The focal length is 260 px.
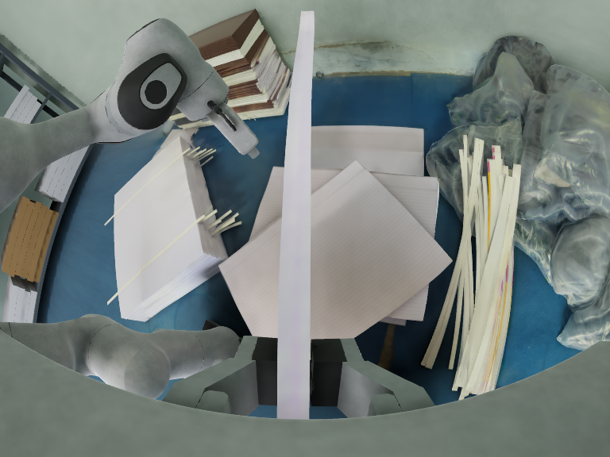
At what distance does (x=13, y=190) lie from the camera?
0.149m

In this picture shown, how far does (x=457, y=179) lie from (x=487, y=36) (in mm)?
520

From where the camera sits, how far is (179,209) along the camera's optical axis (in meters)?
0.735

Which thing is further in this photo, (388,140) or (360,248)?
(388,140)

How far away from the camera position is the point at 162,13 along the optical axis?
2.170 feet

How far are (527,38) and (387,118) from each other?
580mm

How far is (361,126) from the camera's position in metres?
0.761

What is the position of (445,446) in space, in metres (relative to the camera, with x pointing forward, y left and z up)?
(0.025, -0.020, -0.032)

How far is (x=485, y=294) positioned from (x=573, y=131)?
0.408 meters

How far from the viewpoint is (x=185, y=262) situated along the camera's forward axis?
2.150 feet

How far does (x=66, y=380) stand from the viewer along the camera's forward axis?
3.0cm

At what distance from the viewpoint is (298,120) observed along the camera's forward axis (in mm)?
89

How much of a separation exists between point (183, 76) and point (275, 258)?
38.8 centimetres

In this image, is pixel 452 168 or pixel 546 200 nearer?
pixel 546 200

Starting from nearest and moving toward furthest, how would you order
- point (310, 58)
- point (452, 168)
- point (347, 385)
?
point (347, 385)
point (310, 58)
point (452, 168)

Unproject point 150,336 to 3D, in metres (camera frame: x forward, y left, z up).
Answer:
(0.370, 0.263, -0.183)

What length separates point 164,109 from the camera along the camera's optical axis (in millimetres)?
280
